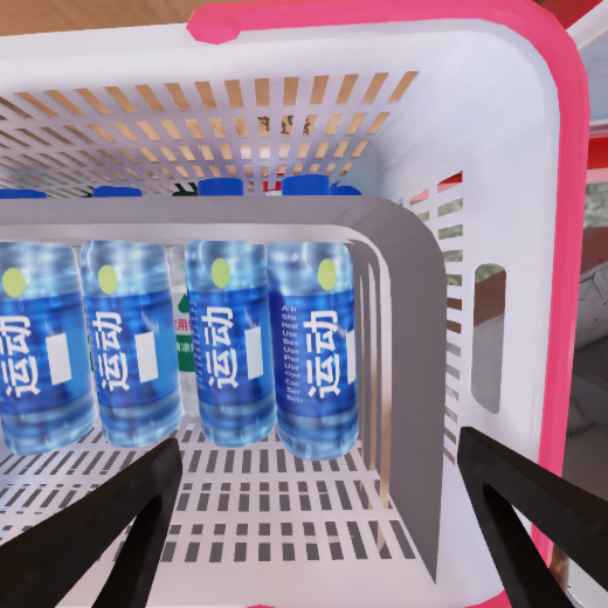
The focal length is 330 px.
Which one's nearer, the surface at x=337, y=382 or the full white basket at x=496, y=103?

The full white basket at x=496, y=103

What distance separates the blue drink bottle at x=320, y=325 from the camera?

23.7 cm

Next, the distance between the full white basket at x=496, y=103 and the blue drink bottle at x=320, y=325.

15.8 cm

Now find how far the surface at x=205, y=255 is from the surface at x=112, y=478.

17.9 cm

Pick the farther one: the surface at x=263, y=564 or the surface at x=30, y=284.

The surface at x=30, y=284

Please tell me the depth of the surface at x=112, y=478 as seen from the camera.

8.1 cm

Relative to the camera, is the surface at x=205, y=255 farther off than the surface at x=53, y=76?

Yes

